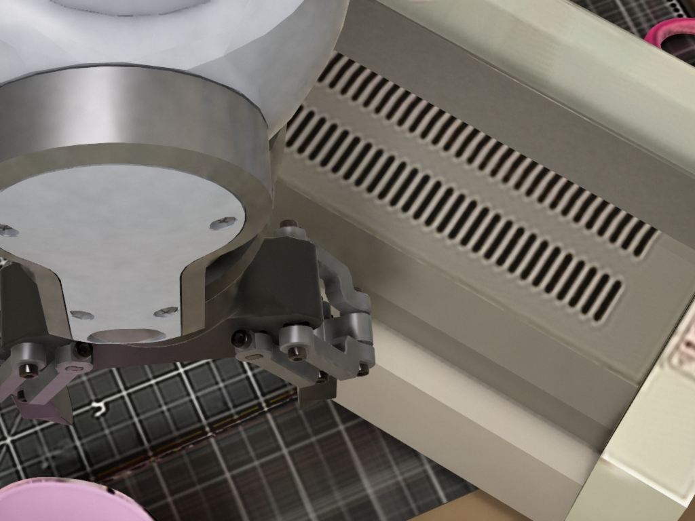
<question>At what distance from the camera does the surface at <339, 509> appear? In cm, please. Just the number.</question>
<answer>70.7</answer>
<question>The surface at <423, 519> to the surface at <220, 134>, how far? In cm, please. Just the number.</question>
<answer>42.8</answer>
<question>Which is the more distant of the surface at <33, 93> and the surface at <653, 7>?</question>
<answer>surface at <653, 7></answer>
<question>How far off is the surface at <423, 519> from whoever took this picture? In cm, please. Just the number.</question>
<answer>70.9</answer>
<question>Which of the surface at <220, 134> or the surface at <134, 471> is the shorter distance from the camera?</question>
<answer>surface at <220, 134></answer>
<question>Find out if the surface at <388, 506> is farther than 200 cm from the camera</question>
<answer>nope</answer>
<question>dist the surface at <33, 93> to the surface at <134, 471>? In cm, please. Just the number.</question>
<answer>42.9</answer>
